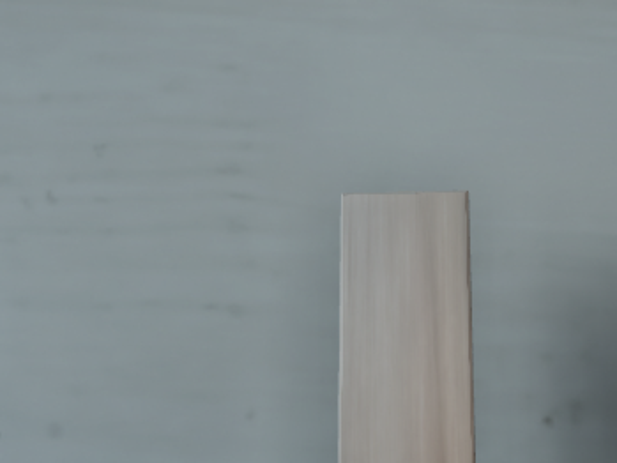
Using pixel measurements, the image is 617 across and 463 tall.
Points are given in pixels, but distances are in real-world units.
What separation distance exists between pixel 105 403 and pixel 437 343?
0.247 ft

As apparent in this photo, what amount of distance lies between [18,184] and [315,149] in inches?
2.22

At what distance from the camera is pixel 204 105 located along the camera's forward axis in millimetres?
188

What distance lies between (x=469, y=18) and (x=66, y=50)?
80mm

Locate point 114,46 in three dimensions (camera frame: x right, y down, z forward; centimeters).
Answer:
(-3.8, -3.6, 19.4)

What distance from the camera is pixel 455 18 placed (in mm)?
188

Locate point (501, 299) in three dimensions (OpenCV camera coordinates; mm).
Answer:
(35, 12, 172)

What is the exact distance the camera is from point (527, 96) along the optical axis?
0.182 metres

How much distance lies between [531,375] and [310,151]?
0.059m

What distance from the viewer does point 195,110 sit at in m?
0.188

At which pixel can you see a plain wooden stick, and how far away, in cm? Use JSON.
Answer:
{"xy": [384, 394], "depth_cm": 12.2}

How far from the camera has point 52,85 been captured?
193 mm

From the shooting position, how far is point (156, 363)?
17.5cm

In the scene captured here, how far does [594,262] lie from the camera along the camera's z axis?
0.172 meters

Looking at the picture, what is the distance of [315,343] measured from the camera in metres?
0.173
